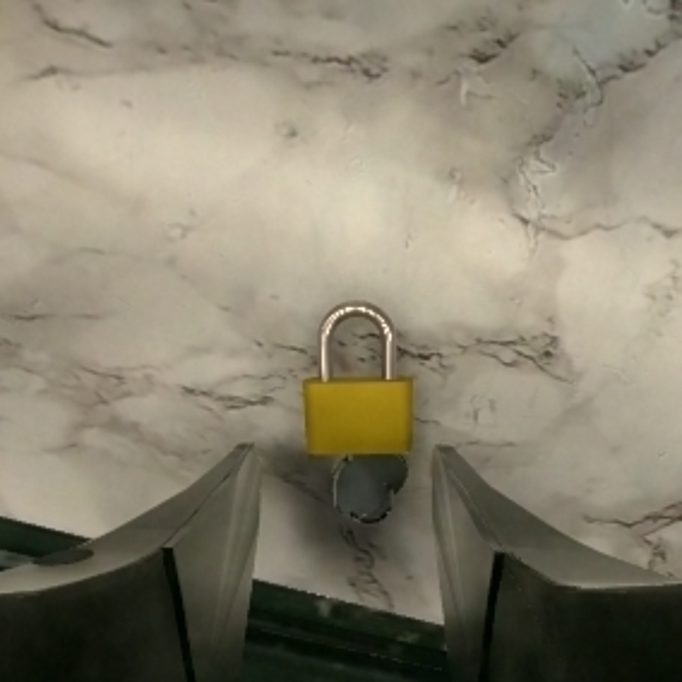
> Is it more than 19 centimeters from the camera to the spot at pixel (459,241)? True or false?
false
> is the spot at pixel (198,668) further away than 4 centimeters from cam
True or false?
true
> What depth would a depth sensor at the camera report for the spot at pixel (539,404)?
15.2 centimeters
> Depth-wise, the spot at pixel (219,639) or the spot at pixel (106,507): which comes first?
the spot at pixel (219,639)
> does the spot at pixel (637,519) sit further than 30 centimeters away from the lens
True or false?
false
> Give me the depth of the spot at pixel (368,22).
14.9 centimeters
> What is the direct line distance between the spot at pixel (106,507) and the spot at pixel (198,668)?
10.5 centimeters
> For the log: distance between the spot at pixel (637,519) and the spot at pixel (459,241)?
12.0 centimeters
